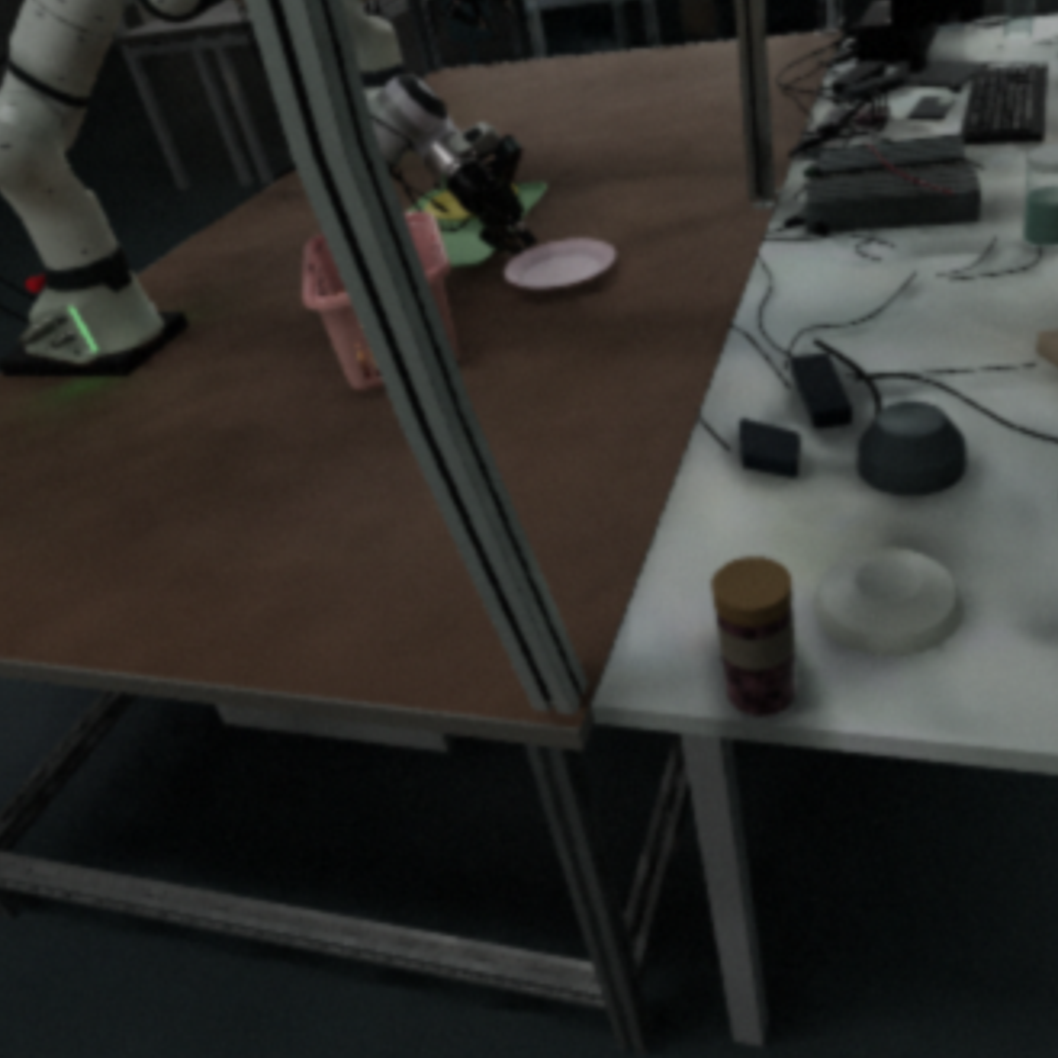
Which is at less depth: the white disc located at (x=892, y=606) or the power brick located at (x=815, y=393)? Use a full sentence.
Out of the white disc located at (x=892, y=606) and the power brick located at (x=815, y=393), closest to the camera is the white disc.
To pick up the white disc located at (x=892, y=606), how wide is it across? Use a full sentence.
The span of the white disc located at (x=892, y=606) from edge to edge is 134 mm.
